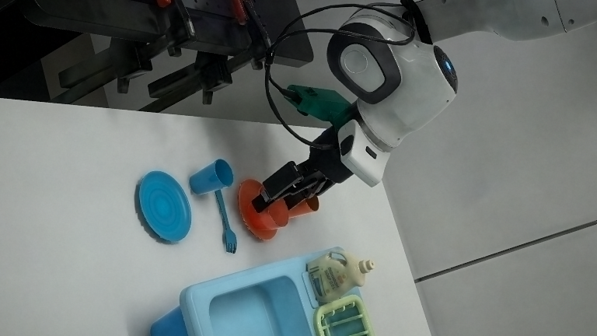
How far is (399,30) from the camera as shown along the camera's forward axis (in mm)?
1206

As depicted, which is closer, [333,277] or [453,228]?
[333,277]

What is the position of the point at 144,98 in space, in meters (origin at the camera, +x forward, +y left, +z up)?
(2.095, 0.371, 0.168)

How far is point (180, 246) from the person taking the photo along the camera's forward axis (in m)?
1.161

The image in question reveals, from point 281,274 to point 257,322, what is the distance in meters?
0.079

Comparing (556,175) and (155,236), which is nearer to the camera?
(155,236)

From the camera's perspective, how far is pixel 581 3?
41.08 inches

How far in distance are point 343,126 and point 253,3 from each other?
0.808ft

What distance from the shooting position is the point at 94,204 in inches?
41.58

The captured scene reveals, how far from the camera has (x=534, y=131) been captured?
5.203ft

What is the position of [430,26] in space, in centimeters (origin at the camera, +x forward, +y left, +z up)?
(122.6, -18.6, 20.0)

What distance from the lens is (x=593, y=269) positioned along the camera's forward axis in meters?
1.527

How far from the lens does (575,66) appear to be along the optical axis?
154.7 cm

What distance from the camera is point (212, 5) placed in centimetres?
119.7

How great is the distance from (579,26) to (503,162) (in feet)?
1.857

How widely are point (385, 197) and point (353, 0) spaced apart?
0.414 meters

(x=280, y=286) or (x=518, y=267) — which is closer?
(x=280, y=286)
